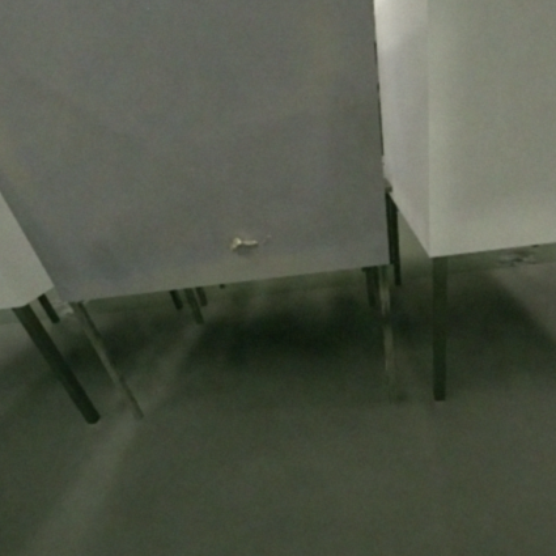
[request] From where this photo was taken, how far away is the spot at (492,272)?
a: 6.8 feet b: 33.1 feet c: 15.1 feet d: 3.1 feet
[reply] a: 6.8 feet
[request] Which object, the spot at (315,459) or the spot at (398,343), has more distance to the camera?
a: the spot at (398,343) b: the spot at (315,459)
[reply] a: the spot at (398,343)
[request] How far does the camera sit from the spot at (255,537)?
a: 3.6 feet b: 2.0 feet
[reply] a: 3.6 feet
